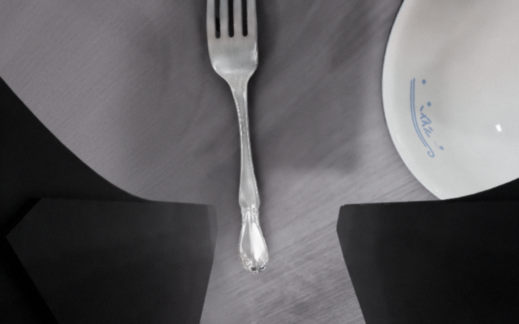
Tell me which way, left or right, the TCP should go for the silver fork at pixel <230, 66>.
left

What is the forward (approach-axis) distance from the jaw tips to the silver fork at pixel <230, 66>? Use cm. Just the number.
7.1

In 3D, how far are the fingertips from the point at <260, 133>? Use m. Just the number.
0.074

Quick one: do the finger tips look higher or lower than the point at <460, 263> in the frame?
Higher

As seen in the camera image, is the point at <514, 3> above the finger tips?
Yes

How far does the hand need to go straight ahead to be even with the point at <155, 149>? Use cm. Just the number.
8.1

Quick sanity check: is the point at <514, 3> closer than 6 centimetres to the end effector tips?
No

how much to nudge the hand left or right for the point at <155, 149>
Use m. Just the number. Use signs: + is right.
-0.068

